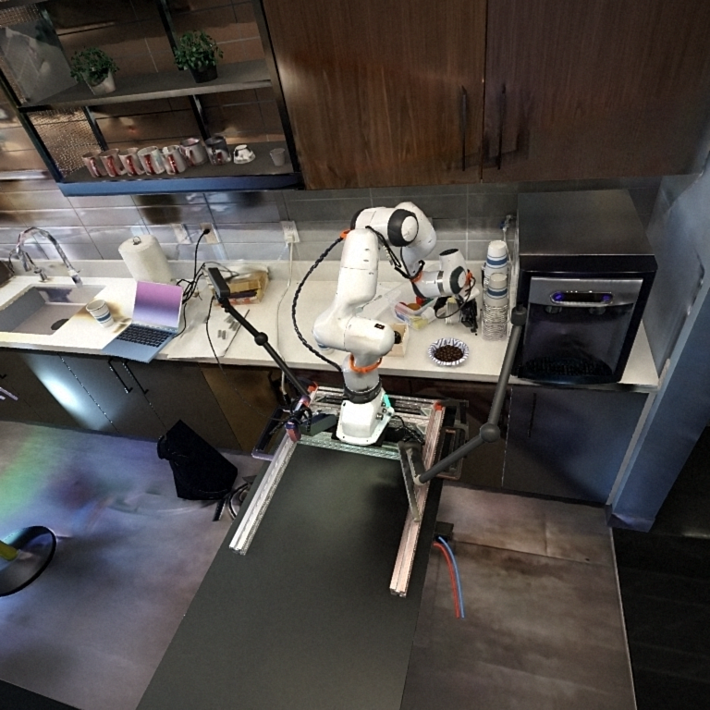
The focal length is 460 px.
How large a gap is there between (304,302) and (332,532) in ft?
3.87

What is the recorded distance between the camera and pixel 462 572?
2.00 meters

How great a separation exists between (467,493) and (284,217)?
1.60 m

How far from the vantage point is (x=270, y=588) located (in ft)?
4.00

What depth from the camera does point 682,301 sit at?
4.524 ft

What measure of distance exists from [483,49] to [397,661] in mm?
1550

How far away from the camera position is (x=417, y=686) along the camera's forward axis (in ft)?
5.65

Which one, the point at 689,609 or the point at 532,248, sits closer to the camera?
the point at 532,248

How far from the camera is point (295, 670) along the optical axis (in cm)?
107.0

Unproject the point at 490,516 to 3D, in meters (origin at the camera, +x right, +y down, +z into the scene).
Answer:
(0.639, 0.761, 2.169)

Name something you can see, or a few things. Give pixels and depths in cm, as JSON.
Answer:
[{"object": "mug", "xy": [197, 150], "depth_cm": 179.5}, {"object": "countertop appliance", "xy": [612, 267], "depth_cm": 130.3}, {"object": "cupboard door", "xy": [579, 452], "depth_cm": 184.4}, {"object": "black bag", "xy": [201, 464], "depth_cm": 240.5}]

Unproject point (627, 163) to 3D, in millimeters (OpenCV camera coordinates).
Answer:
(785, -553, 1326)

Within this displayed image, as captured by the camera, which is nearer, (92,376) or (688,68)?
(688,68)

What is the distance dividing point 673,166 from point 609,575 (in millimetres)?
1572

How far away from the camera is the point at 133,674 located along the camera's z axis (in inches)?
74.79

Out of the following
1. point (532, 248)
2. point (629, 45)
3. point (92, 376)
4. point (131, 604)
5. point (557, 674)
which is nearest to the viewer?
point (629, 45)

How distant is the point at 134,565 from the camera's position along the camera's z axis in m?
2.26

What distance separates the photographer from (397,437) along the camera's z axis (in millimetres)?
1529
